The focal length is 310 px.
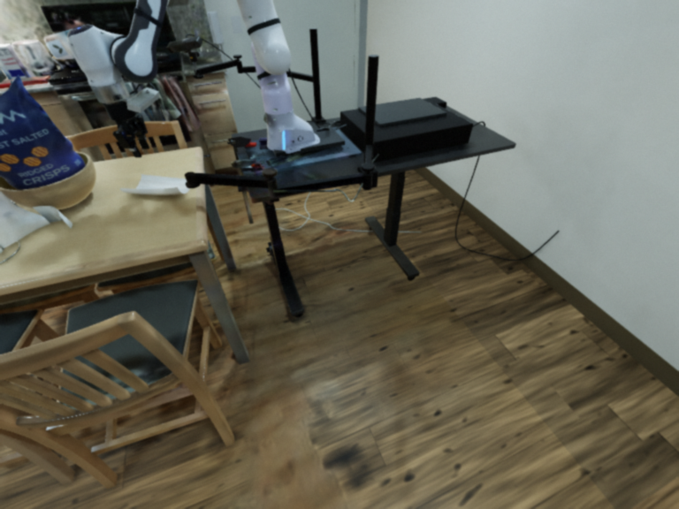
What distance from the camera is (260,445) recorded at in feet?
4.146

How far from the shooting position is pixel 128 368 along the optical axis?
1.024 metres

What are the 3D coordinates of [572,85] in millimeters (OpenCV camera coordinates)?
(1076, -782, 1449)

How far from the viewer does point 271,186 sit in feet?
2.864

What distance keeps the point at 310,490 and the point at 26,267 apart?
118.3 centimetres

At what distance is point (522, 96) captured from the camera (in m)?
1.692

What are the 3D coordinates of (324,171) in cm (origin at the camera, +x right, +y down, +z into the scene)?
(-5.9, -33.2, 125.9)

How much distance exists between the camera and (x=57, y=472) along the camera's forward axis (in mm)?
1136

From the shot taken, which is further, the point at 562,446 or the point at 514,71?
the point at 514,71

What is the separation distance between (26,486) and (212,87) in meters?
2.395

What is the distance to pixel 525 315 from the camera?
169.8 cm

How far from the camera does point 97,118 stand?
210.3cm

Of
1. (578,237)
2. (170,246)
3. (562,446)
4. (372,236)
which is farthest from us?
(372,236)

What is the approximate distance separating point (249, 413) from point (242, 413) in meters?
0.031

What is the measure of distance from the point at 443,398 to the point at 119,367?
122.9cm

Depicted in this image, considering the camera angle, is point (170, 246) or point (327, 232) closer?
point (170, 246)

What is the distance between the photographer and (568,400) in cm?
137.4

